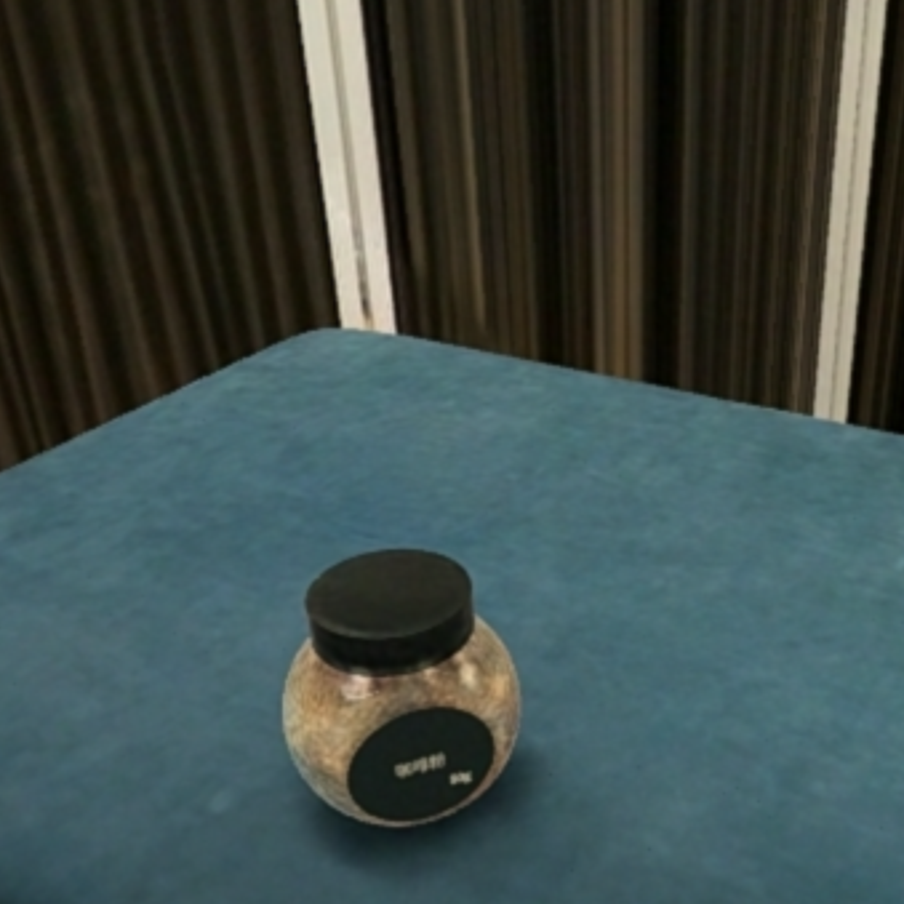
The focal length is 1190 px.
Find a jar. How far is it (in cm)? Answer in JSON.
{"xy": [452, 742], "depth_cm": 46.6}
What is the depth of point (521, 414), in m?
0.845
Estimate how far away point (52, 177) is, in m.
1.150
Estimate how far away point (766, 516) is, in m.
0.709
